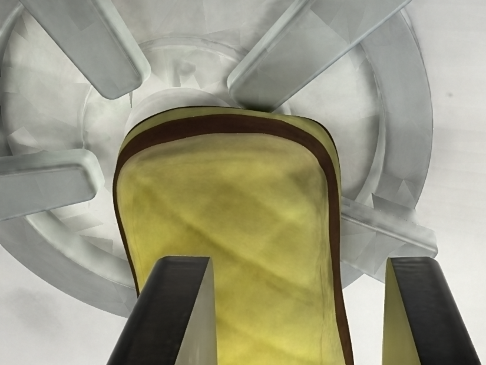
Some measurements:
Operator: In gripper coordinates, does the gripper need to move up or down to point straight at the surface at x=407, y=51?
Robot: up
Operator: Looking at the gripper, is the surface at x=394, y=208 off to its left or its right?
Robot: right
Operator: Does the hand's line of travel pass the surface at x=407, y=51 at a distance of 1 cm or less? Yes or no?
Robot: no
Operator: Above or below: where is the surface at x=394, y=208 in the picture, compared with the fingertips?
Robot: above
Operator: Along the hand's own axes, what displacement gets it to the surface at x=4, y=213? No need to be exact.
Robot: left: 8 cm, down: 2 cm and forward: 8 cm
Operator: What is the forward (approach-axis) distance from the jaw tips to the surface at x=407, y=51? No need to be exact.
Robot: 9 cm
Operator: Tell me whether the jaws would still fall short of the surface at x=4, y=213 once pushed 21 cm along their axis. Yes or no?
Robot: no
